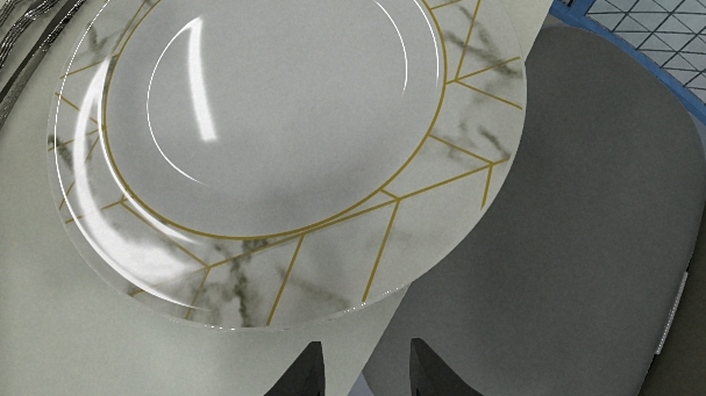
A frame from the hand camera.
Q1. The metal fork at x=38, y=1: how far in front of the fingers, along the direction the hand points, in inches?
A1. 7.9

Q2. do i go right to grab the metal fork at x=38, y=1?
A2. No

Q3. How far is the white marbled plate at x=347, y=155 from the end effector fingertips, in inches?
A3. 3.7

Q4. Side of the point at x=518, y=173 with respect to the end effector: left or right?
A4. right

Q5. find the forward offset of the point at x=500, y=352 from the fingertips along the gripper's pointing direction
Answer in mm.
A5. 222

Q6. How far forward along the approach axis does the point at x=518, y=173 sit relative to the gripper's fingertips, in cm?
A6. 34.4

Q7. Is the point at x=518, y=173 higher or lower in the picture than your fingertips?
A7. Higher

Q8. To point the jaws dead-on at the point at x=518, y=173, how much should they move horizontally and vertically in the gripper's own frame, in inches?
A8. 7.4 right and 1.9 down

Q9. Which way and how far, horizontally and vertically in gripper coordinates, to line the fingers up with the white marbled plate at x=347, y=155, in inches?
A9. 0.2 left and 1.5 up

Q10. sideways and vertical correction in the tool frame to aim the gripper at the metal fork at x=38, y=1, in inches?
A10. 10.8 left and 6.7 up

